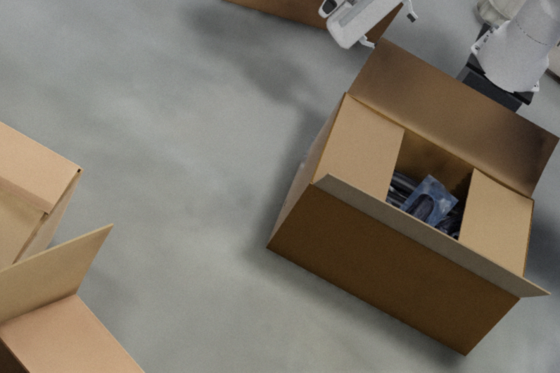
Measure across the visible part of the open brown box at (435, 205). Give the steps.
Actual size: about 46.1 cm
Endpoints: (315, 137), (526, 257)
Size in pixels = sqrt((526 - 315)^2 + (257 - 137)^2) = 243 px
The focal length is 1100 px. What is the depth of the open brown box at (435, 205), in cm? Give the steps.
Depth = focal length * actual size / size in pixels = 1100 * 46.1 / 243 = 208.7 cm
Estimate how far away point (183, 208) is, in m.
2.054
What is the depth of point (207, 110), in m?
2.280
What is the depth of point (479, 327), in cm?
207.2
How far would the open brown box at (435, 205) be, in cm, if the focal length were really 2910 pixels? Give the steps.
Depth = focal length * actual size / size in pixels = 2910 * 46.1 / 243 = 552.1 cm
